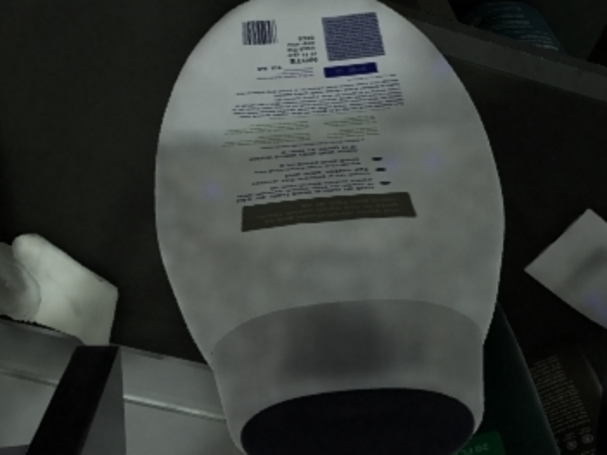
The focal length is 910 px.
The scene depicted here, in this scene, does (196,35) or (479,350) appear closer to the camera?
(479,350)

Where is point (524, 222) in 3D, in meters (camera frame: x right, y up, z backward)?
(0.106, 0.003, -0.445)

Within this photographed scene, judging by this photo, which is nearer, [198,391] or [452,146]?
[452,146]

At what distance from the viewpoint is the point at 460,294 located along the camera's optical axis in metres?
0.22

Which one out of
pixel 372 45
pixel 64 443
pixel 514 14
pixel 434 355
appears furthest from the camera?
pixel 514 14

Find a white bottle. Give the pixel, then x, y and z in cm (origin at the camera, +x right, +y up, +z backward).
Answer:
(256, 127), at (-1.6, 3.4, -30.5)

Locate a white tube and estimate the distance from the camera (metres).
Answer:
[576, 260], 0.451 metres

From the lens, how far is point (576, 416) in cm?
44.5

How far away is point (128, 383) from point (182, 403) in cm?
2.9

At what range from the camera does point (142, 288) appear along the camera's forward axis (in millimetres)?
457

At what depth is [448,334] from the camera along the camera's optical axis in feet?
0.69

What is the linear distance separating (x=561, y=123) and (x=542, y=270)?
8.0 cm

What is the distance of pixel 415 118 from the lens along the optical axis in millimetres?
303

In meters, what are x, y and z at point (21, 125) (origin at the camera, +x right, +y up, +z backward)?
(-0.126, 0.046, -0.402)

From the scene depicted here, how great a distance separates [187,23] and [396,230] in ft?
0.60

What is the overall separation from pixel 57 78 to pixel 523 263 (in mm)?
241

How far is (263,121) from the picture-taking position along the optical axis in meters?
0.31

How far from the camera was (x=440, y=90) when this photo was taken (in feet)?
1.03

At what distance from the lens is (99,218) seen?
432 mm
